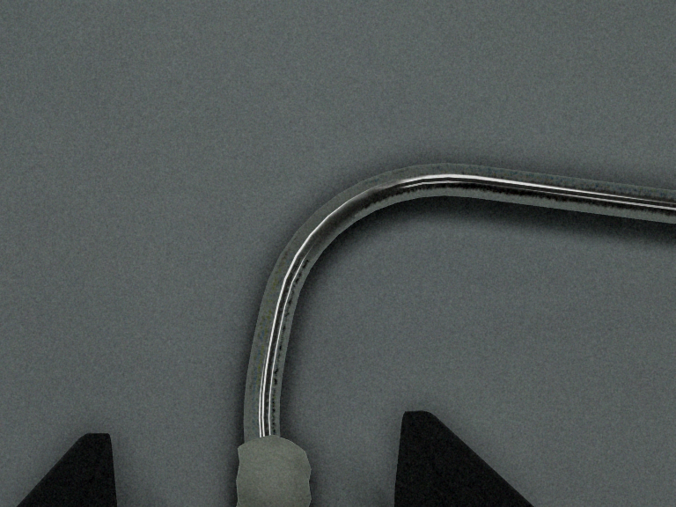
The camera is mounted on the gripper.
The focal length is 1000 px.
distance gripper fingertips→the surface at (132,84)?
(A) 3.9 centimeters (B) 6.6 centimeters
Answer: (B) 6.6 centimeters
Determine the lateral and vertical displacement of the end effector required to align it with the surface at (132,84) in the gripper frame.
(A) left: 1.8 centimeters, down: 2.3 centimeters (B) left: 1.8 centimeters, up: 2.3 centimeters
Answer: (B) left: 1.8 centimeters, up: 2.3 centimeters
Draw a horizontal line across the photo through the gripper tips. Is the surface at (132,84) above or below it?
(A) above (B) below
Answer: (A) above
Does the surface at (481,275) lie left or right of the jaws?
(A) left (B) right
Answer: (B) right
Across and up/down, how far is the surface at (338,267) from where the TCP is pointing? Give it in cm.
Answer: right: 1.2 centimeters, up: 0.5 centimeters
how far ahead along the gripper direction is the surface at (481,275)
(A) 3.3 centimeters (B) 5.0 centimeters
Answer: (A) 3.3 centimeters
